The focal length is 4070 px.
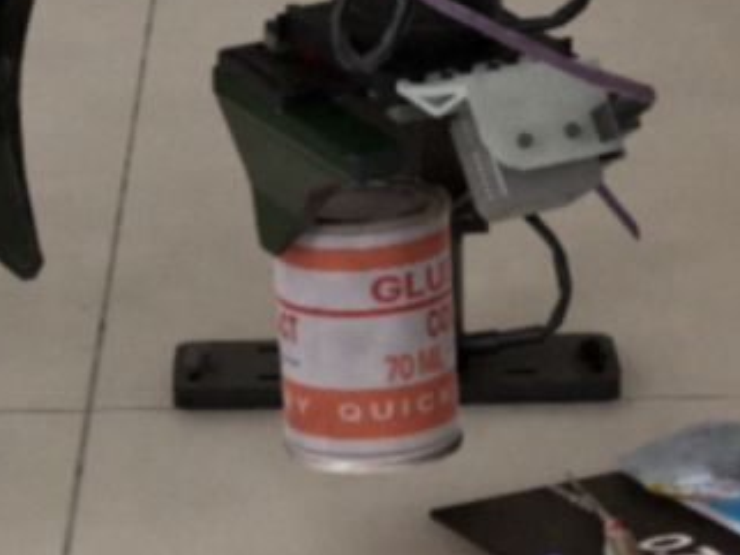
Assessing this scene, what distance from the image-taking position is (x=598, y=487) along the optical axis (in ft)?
5.537

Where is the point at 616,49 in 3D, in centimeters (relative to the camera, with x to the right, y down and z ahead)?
(14.8, -13.7, 243.9)

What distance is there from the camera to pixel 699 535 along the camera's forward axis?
1.631 meters

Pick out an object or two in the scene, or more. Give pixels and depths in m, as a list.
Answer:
- orange white can [372,397]: 1.564 m

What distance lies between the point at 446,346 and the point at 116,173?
25.14 inches

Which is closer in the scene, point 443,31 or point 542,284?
point 443,31

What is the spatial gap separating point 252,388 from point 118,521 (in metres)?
0.147

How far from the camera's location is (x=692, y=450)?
5.544 ft

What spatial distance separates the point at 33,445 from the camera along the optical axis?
5.787ft

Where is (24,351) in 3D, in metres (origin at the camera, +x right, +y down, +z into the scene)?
(-0.161, 0.034, 1.892)

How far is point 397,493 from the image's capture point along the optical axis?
5.568 feet

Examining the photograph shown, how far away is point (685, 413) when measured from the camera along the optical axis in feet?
5.874

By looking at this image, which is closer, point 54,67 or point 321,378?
point 321,378

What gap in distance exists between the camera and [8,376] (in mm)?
1856

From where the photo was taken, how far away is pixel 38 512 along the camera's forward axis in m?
1.683

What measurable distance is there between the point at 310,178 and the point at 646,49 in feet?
3.174

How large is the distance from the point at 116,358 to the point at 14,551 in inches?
9.93
